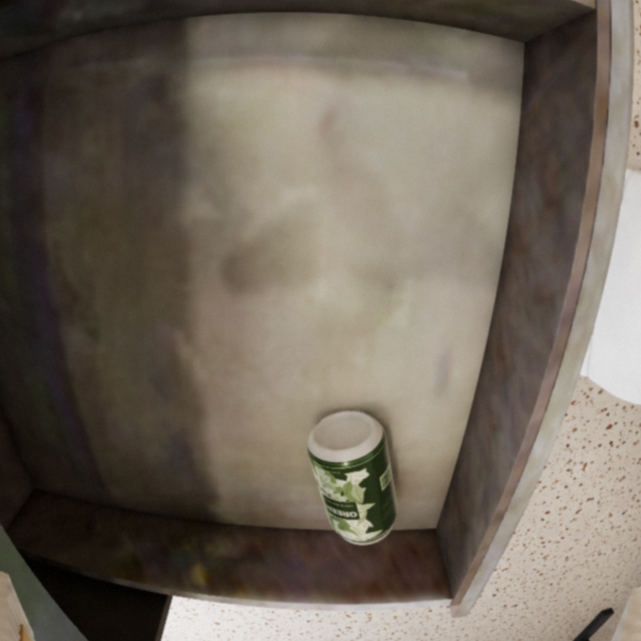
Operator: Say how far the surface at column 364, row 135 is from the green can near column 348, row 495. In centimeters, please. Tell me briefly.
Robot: Straight line: 27.3 centimeters.
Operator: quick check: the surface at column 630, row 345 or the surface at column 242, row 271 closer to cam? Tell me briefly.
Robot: The surface at column 242, row 271 is in front.
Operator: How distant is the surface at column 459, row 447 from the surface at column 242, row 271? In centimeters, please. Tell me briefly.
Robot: Roughly 25.8 centimeters.
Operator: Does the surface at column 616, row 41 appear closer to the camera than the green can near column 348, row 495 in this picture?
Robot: yes
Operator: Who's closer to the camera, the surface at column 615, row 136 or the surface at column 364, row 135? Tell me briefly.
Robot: The surface at column 615, row 136 sits closer.
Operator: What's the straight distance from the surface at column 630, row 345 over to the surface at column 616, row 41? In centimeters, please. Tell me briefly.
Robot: Around 50.1 centimeters.
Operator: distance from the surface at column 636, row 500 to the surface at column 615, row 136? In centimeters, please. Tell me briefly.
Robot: It's about 137.1 centimeters.
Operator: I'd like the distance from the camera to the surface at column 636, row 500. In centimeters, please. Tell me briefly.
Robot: Roughly 98.3 centimeters from the viewpoint.
